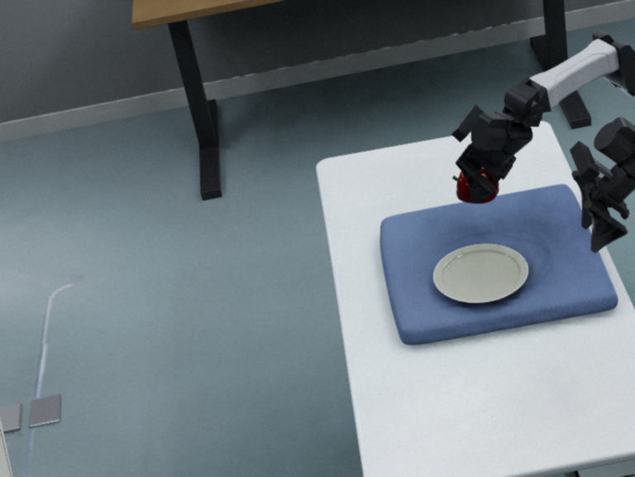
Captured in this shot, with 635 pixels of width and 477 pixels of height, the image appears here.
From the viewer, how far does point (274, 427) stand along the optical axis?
11.844ft

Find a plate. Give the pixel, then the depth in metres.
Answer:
[470,281], 2.715 metres

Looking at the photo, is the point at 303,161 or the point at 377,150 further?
the point at 303,161

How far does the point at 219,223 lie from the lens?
175.85 inches

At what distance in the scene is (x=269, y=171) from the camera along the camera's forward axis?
4676 mm

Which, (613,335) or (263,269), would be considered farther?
(263,269)

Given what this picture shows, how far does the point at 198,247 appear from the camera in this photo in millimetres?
4372

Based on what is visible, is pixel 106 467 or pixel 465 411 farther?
pixel 106 467

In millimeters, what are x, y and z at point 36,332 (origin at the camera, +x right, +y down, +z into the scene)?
(-879, 294, 4144)

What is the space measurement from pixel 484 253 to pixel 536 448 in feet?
1.730

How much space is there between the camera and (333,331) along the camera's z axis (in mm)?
3899

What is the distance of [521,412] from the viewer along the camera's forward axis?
246.1 cm

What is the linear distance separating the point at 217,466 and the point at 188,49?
1.654 m

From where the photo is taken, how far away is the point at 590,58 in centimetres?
269.2

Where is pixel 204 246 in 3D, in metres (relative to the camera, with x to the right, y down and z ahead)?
(-0.373, 0.026, 4.370)

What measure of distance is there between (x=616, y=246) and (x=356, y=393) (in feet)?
5.461

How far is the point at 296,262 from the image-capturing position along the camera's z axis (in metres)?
4.208

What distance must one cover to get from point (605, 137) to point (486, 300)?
0.445 meters
